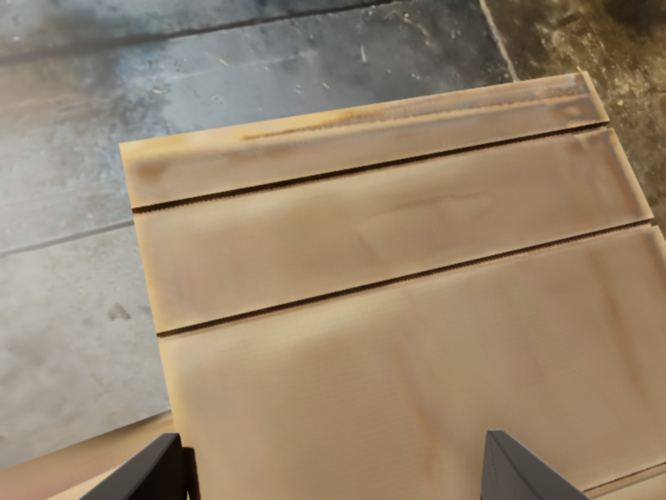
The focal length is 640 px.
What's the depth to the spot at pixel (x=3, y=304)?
49.1 cm
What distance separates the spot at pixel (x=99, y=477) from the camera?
17.8 cm
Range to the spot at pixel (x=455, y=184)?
14.5 cm
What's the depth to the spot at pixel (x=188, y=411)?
11.8 cm
